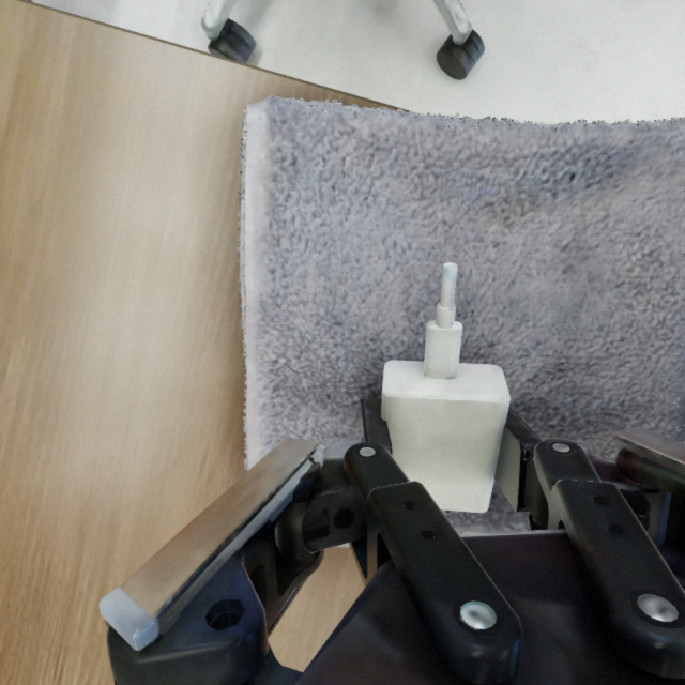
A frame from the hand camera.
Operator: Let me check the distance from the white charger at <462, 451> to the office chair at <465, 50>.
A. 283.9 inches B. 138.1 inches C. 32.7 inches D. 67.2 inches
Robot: C.
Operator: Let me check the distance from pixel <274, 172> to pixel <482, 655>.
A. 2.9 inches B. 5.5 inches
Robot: B.
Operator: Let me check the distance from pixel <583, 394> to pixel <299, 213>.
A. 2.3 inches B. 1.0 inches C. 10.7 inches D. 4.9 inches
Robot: D.
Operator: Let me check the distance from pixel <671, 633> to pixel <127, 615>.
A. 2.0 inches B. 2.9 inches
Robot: B.
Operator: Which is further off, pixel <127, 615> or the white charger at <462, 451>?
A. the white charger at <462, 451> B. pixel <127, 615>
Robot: A.
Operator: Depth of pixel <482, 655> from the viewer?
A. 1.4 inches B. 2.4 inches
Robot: B.
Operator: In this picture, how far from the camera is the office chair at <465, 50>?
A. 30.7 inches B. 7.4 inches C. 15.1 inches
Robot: A.
